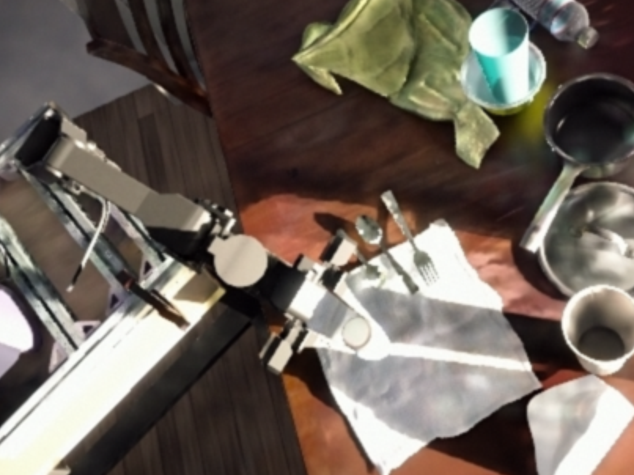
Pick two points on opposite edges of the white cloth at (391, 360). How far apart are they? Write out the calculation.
Real span ~ 29.5 cm
Edge pixels: (333, 395), (500, 296)
Apparent span = sqrt((500 - 333)**2 + (395 - 296)**2) = 194 px
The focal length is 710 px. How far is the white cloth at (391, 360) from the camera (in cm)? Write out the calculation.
Depth = focal length * real span / apparent span = 710 * 29.5 / 194 = 108.0 cm
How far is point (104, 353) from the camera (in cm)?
116.3
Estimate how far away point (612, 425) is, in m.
0.922
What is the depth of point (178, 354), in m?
2.021
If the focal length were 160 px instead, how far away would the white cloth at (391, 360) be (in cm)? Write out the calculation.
Depth = focal length * real span / apparent span = 160 * 29.5 / 194 = 24.3 cm
